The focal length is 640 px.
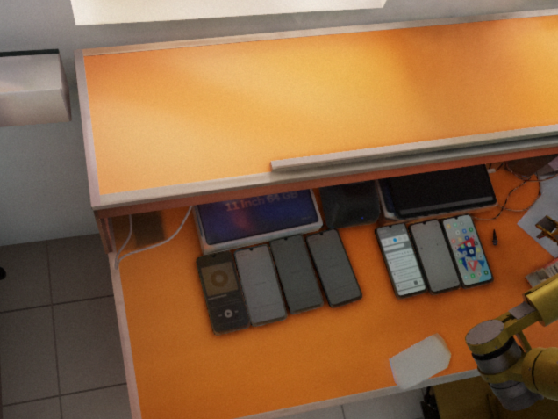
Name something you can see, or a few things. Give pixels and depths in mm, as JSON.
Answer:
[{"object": "phone", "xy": [256, 293], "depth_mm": 1381}, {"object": "long grey rail", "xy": [547, 131], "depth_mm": 1263}]

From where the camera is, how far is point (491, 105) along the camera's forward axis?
1282 millimetres

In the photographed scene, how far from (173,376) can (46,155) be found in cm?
67.2

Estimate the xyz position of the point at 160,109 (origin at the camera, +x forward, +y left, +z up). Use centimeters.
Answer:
(115.9, 21.3, 18.1)

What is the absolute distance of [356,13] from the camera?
1278 millimetres

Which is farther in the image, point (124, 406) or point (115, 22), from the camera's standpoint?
point (124, 406)

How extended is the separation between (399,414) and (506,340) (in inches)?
47.90

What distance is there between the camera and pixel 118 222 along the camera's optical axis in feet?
4.567

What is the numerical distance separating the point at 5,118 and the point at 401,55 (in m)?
0.782

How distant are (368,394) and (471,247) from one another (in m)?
0.426

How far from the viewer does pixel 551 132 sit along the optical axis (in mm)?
1264

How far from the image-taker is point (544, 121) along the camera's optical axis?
129.1cm

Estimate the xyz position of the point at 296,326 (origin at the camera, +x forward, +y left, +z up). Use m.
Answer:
(1.384, -0.039, -0.252)

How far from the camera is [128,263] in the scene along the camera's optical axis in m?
1.365

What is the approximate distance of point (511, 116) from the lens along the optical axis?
4.204ft

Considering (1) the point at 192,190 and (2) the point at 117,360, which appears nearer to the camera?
(1) the point at 192,190

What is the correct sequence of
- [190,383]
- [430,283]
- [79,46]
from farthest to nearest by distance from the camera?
[430,283], [190,383], [79,46]

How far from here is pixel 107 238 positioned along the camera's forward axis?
4.172ft
